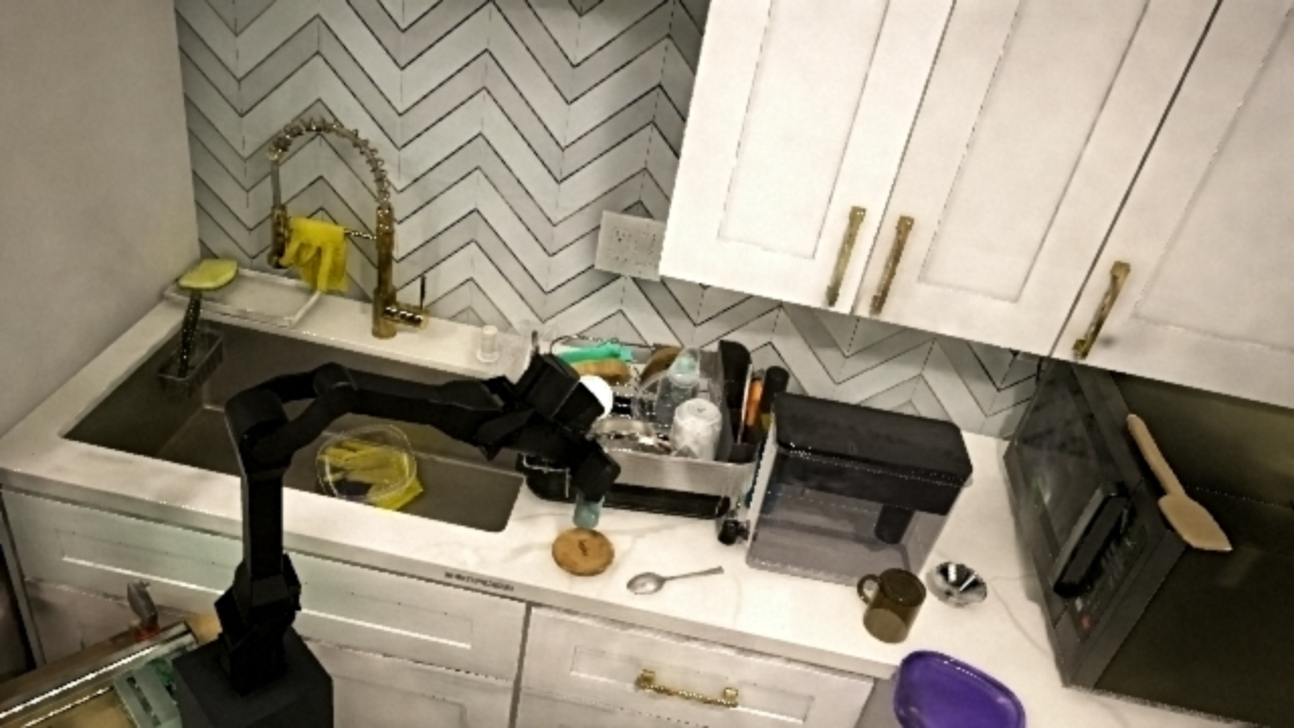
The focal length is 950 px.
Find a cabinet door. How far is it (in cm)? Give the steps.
Position in the image: (979, 217)
Edge pixels: (913, 117), (1127, 188)
Apparent span = √((1127 − 913)² + (188 − 117)²) = 225 px
Physical span ≈ 30.4 cm
Distance = focal length × physical span ÷ apparent span = 950 × 30.4 ÷ 225 = 128.4 cm
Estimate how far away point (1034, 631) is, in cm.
146.4
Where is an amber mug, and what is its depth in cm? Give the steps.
Position in the image: (890, 593)
Edge pixels: (891, 568), (891, 642)
Apparent span = 642 − 568 = 74 px
Physical span ≈ 10.7 cm
Distance = focal length × physical span ÷ apparent span = 950 × 10.7 ÷ 74 = 137.4 cm
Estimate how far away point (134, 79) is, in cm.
157.8
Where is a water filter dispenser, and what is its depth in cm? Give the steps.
Position in the image: (846, 534)
Edge pixels: (756, 484), (934, 545)
Apparent span = √((934 − 756)² + (545 − 484)²) = 188 px
Physical span ≈ 27.8 cm
Distance = focal length × physical span ÷ apparent span = 950 × 27.8 ÷ 188 = 140.5 cm
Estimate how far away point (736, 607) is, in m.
1.403
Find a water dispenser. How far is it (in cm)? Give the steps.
Position in the image: (864, 435)
Edge pixels: (774, 419), (968, 451)
Apparent span = √((968 − 774)² + (451 − 419)²) = 197 px
Physical span ≈ 28.8 cm
Distance = focal length × physical span ÷ apparent span = 950 × 28.8 ÷ 197 = 138.9 cm
